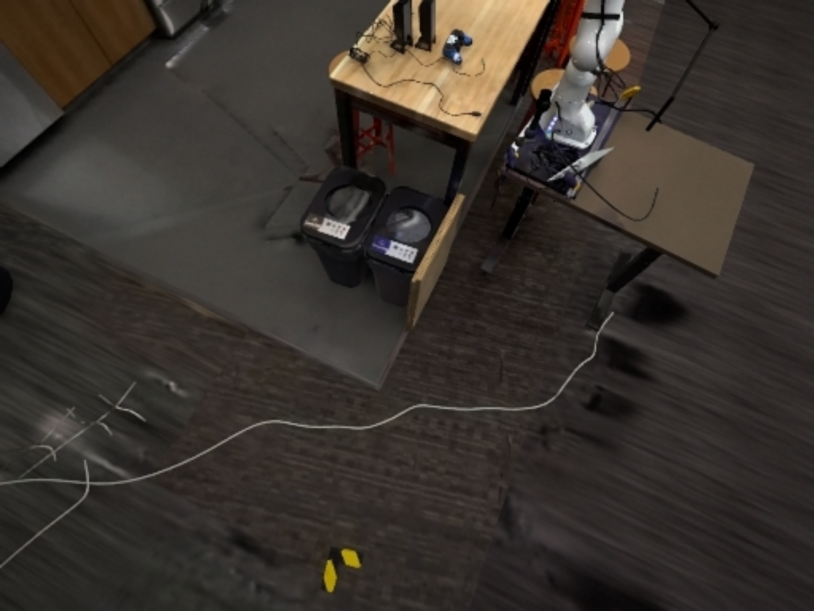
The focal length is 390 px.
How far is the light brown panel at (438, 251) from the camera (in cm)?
177.5
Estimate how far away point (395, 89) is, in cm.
146.1
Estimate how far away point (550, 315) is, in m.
2.197
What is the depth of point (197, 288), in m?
2.149
